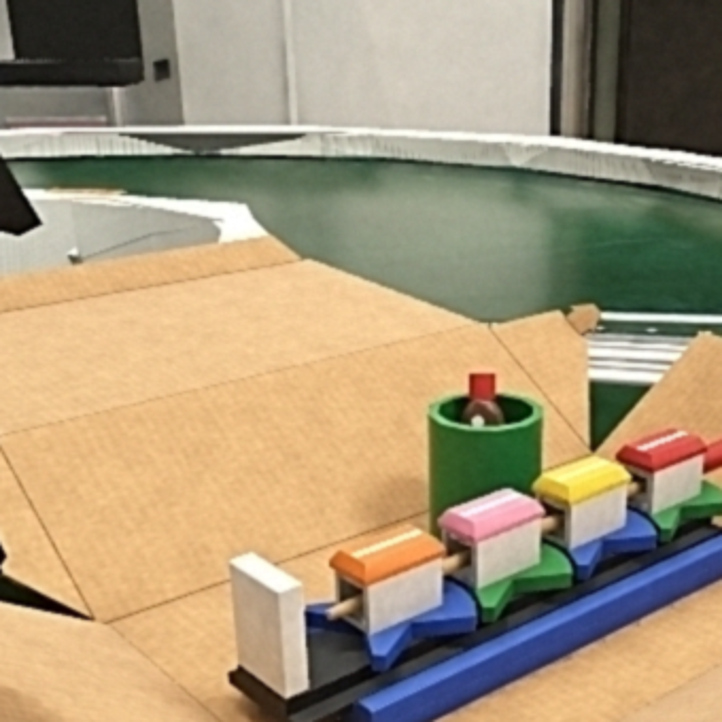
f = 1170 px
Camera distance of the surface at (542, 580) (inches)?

15 in

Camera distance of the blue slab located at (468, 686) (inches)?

14 in

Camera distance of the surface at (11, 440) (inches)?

19 in

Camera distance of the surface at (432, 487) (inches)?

19 in

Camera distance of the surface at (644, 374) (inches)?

28 in

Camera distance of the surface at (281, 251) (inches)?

29 in

